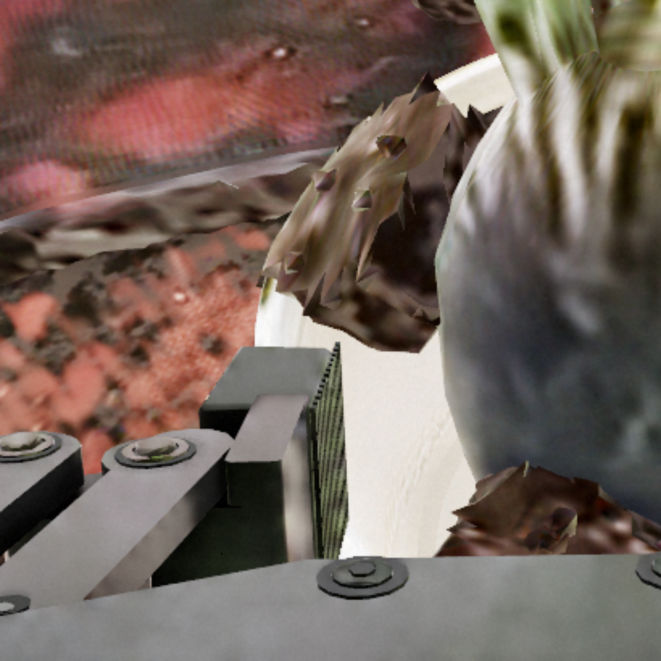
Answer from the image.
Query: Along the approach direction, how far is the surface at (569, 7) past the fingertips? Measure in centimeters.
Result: 2.7
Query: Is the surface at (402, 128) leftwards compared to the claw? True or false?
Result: True.
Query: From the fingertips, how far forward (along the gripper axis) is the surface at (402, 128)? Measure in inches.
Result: 2.8
